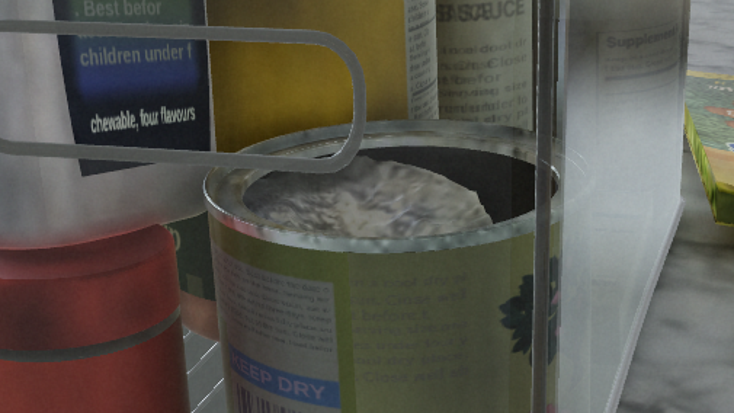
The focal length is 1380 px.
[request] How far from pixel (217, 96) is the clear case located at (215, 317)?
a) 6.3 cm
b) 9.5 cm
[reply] b
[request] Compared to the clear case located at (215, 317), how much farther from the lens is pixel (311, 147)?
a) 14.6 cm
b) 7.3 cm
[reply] b
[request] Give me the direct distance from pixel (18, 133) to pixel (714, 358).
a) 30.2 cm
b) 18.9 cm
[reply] b
